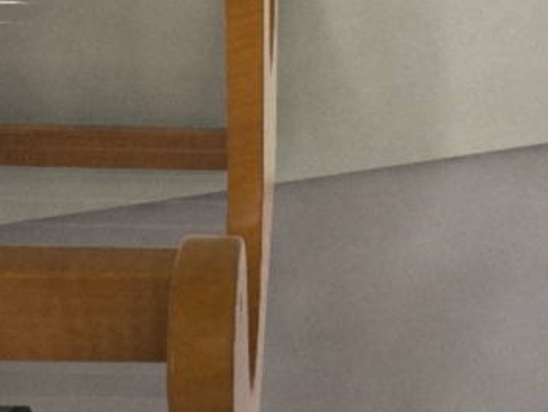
distance the spot at pixel <508, 31> and the spot at pixel <50, 319>
Answer in m.
=> ~0.331 metres.
Which is nearer in depth, the spot at pixel <258, 69> or the spot at pixel <405, 0>?
=> The spot at pixel <258, 69>.
How far away does the spot at pixel <50, 319> sit from the point where this was shot in m?
=> ~0.162 metres.
Need depth of the spot at pixel <36, 337> from the camera. Answer in m.
=> ~0.164 metres.
How far away does the spot at pixel <508, 31> sit from the point where this was shot in m?
=> ~0.434 metres.
How far is the spot at pixel <256, 305> from where the picture was taken in m?
=> ~0.268 metres.
What depth does the camera see the spot at pixel <341, 19> at in m?
=> ~0.434 metres.
